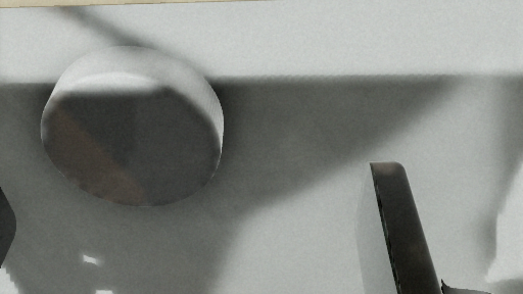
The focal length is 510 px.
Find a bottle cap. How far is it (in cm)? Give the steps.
Position in the image: (151, 139)
Opposite edges: (46, 104), (221, 148)
Span in the image = √((221 − 46)² + (148 − 104)²) = 180 px
True span ≈ 3.8 cm
Depth = focal length × true span / span in the image = 510 × 3.8 / 180 = 10.8 cm
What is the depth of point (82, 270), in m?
0.165
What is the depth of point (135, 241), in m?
0.155
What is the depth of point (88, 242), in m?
0.156
